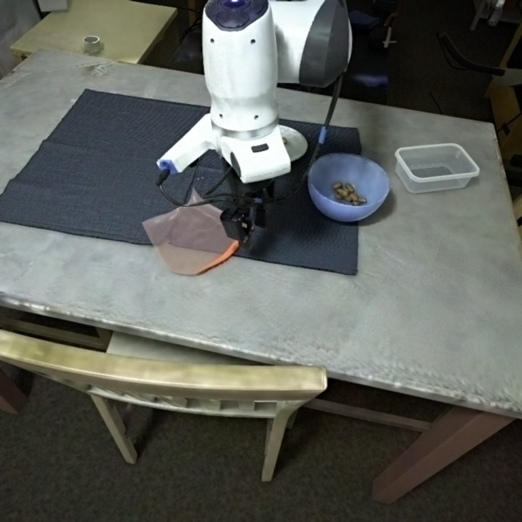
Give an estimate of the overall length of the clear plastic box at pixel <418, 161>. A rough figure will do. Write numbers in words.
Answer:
sixteen centimetres
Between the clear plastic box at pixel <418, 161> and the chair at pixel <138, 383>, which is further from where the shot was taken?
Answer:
the clear plastic box
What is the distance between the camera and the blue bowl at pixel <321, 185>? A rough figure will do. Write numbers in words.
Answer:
eighty-five centimetres
